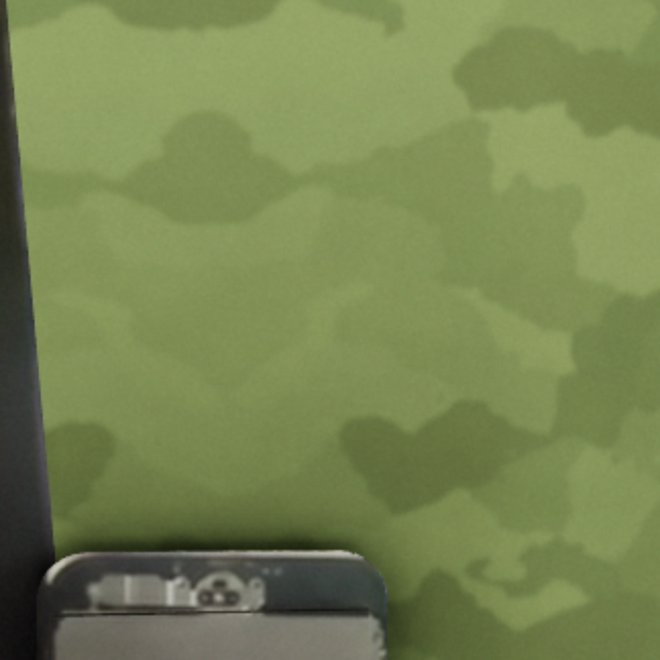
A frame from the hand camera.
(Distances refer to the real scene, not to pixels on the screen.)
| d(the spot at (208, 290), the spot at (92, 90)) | 44mm |
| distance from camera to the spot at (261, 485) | 173mm |
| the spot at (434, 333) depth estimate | 177mm |
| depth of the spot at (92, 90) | 171mm |
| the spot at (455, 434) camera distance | 177mm |
